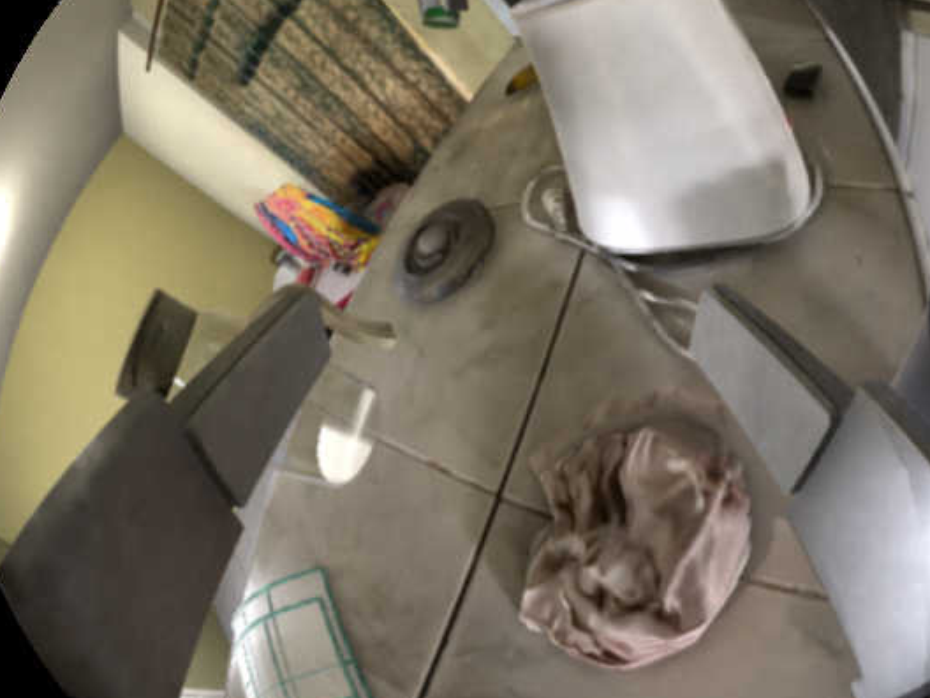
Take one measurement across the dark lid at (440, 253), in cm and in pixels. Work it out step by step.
Physical span ≈ 13.1 cm
Opposite edges: (398, 296), (486, 208)
Apparent span = √((486 − 398)² + (296 − 208)²) = 124 px
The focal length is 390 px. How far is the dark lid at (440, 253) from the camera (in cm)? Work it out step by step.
Depth = focal length × physical span ÷ apparent span = 390 × 13.1 ÷ 124 = 41.2 cm
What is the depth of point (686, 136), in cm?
16.9
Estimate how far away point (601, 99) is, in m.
0.170
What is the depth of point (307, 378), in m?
0.077
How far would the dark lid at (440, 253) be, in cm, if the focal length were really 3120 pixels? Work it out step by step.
Depth = focal length × physical span ÷ apparent span = 3120 × 13.1 ÷ 124 = 329.6 cm
